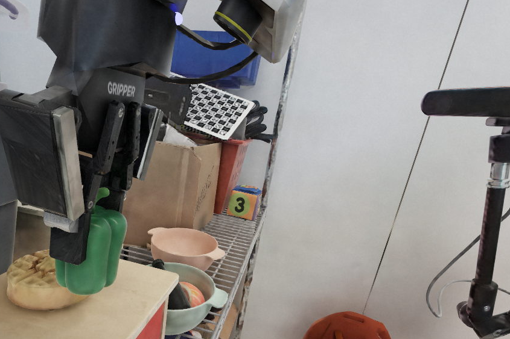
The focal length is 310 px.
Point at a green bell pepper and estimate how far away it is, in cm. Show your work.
Position in the image: (82, 282)
Opposite edges: (71, 292), (120, 213)
Apparent size = sqrt((120 - 71)**2 + (292 - 213)**2) = 93 px
Actual size ~ 6.3 cm
Depth = focal length * actual size / apparent size = 310 * 6.3 / 93 = 21.0 cm
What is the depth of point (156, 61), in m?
0.170
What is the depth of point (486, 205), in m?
0.346
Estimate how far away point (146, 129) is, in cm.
24.6
